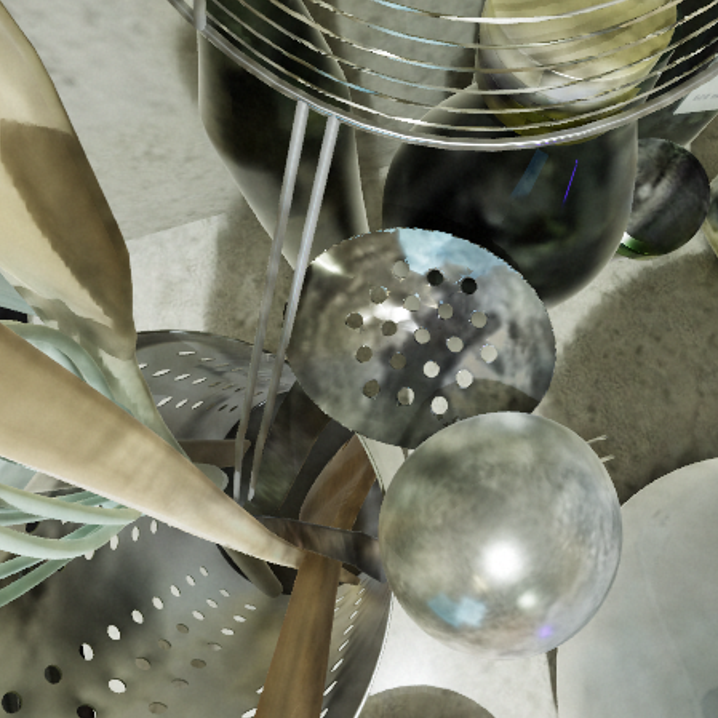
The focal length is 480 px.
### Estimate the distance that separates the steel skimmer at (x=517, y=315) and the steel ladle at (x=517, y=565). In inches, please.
2.2 inches

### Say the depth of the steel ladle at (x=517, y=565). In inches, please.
3.6 inches

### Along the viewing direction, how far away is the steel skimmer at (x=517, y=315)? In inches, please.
4.6 inches

